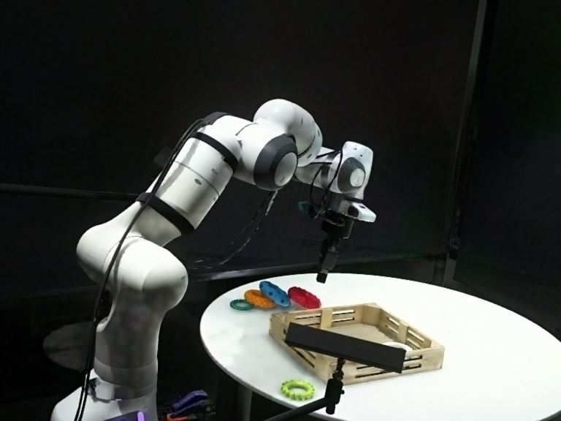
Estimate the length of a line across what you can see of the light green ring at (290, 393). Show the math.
True size ≈ 6.8 cm
Opposite edges: (281, 387), (314, 392)
Apparent size = √((314 − 281)² + (392 − 387)²) = 33 px
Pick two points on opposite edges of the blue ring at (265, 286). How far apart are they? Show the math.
True size ≈ 9.6 cm
Opposite edges: (260, 282), (290, 304)
Apparent size = √((290 − 260)² + (304 − 282)²) = 37 px
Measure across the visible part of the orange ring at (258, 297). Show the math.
True size ≈ 7.3 cm
Opposite edges: (247, 290), (269, 307)
Apparent size = √((269 − 247)² + (307 − 290)²) = 28 px
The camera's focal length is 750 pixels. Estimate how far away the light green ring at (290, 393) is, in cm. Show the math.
Depth = focal length × true size / apparent size = 750 × 6.8 / 33 = 154.5 cm
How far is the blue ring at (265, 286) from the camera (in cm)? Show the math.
Depth = focal length × true size / apparent size = 750 × 9.6 / 37 = 194.6 cm
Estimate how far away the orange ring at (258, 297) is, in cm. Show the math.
Depth = focal length × true size / apparent size = 750 × 7.3 / 28 = 195.5 cm
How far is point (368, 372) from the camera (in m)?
1.595
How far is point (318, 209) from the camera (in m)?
1.687
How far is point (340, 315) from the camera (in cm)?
187.2
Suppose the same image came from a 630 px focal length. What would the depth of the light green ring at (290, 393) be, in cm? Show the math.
Depth = focal length × true size / apparent size = 630 × 6.8 / 33 = 129.8 cm
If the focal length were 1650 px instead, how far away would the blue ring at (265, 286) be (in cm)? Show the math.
Depth = focal length × true size / apparent size = 1650 × 9.6 / 37 = 428.1 cm
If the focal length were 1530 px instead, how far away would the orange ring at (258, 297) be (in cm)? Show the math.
Depth = focal length × true size / apparent size = 1530 × 7.3 / 28 = 398.9 cm
